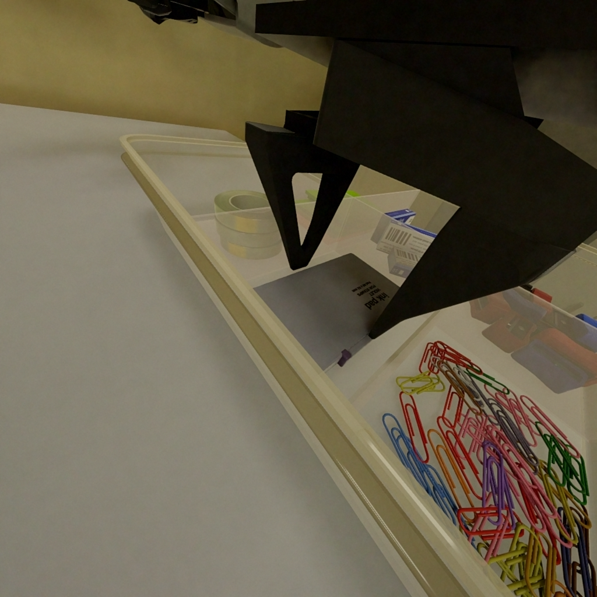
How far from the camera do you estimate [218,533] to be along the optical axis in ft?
0.20

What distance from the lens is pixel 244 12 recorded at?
0.23m

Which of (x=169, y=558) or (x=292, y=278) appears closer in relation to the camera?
(x=169, y=558)

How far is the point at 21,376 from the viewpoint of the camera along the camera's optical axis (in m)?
0.08

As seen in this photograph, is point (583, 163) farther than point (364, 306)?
No

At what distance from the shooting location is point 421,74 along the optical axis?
4.2 cm

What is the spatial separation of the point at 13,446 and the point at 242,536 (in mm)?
79

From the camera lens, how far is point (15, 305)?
0.314 feet

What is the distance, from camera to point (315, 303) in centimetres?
11.8

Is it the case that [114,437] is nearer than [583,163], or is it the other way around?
[583,163]

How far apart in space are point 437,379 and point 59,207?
28.9 centimetres

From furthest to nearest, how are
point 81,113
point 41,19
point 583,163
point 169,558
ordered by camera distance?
1. point 81,113
2. point 41,19
3. point 169,558
4. point 583,163

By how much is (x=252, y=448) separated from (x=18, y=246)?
18.1cm

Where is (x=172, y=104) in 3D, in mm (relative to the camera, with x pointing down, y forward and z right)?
(-402, 414, -261)

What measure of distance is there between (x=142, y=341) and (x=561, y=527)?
18.2cm

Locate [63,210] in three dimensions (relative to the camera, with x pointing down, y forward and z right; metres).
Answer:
(-0.067, 0.153, -0.180)

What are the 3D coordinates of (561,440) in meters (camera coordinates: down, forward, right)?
(0.070, 0.098, 0.129)

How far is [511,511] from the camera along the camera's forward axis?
0.07 meters

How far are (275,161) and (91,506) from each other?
132 mm

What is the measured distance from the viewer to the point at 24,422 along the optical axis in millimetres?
69

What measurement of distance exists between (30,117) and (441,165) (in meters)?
0.53

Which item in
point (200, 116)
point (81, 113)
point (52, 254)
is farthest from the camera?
point (200, 116)

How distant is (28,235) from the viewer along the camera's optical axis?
12.9 cm
